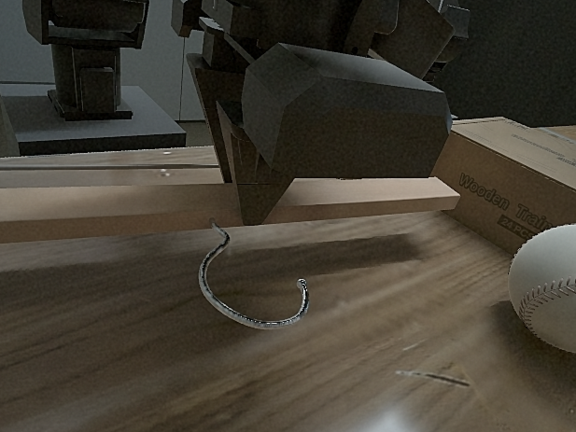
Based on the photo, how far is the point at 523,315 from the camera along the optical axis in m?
0.23

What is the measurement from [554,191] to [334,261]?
0.557ft

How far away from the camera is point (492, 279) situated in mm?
282

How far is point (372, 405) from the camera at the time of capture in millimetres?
178

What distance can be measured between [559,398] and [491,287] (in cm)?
8.3

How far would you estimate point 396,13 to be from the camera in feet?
0.55

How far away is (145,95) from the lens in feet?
1.50

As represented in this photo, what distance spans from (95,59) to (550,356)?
0.41 metres

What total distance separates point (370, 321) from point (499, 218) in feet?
0.55

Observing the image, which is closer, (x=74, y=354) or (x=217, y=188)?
(x=74, y=354)

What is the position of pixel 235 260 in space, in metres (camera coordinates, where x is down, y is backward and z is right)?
(0.027, -0.242, -0.032)

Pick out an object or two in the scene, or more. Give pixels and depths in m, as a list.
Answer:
- wooden trouser hanger (101, 212): 0.183 m

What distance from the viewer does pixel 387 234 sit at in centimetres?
30.4

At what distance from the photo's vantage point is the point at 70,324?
182 mm

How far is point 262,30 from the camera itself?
15.2cm

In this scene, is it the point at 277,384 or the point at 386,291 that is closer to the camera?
the point at 277,384

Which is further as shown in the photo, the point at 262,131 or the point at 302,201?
the point at 302,201

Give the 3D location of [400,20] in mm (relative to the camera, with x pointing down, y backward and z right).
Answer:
(-85, -172, 49)
